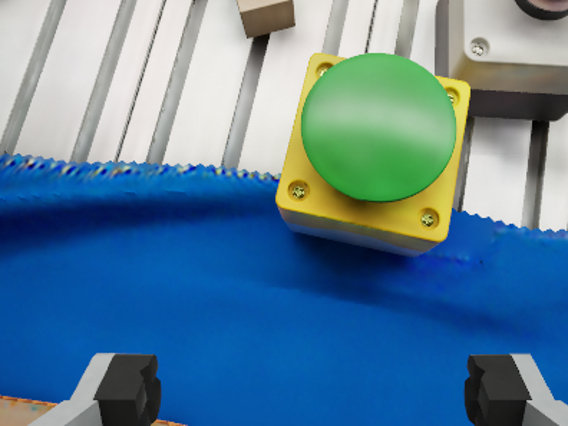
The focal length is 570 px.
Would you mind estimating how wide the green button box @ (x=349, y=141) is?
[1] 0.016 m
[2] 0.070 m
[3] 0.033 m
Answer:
2
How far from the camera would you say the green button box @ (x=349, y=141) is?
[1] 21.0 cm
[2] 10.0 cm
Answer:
1
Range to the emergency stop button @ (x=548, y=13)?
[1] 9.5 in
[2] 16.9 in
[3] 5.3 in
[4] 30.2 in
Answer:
1
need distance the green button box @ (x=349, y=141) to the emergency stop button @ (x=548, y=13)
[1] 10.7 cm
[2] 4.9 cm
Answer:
1
